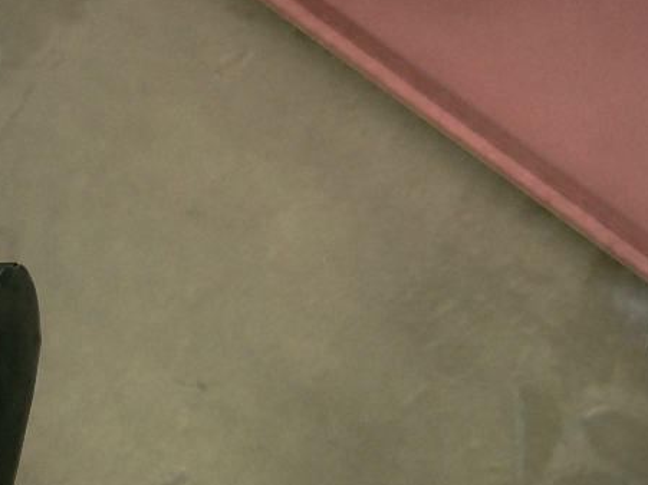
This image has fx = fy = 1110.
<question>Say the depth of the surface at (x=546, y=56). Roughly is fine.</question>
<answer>24 centimeters.</answer>
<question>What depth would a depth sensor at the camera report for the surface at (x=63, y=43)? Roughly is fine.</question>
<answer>25 centimeters.</answer>
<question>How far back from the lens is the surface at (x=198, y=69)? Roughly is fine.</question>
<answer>25 centimeters.</answer>
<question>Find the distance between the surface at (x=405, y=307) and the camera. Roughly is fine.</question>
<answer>24 centimeters.</answer>
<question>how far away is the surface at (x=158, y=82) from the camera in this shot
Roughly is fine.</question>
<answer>25 centimeters.</answer>
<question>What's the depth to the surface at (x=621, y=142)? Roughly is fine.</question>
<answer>24 centimeters.</answer>
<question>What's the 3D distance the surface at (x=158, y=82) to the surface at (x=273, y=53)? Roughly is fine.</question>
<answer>3 centimeters.</answer>
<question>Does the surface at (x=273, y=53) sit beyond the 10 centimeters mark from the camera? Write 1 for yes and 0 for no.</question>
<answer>1</answer>
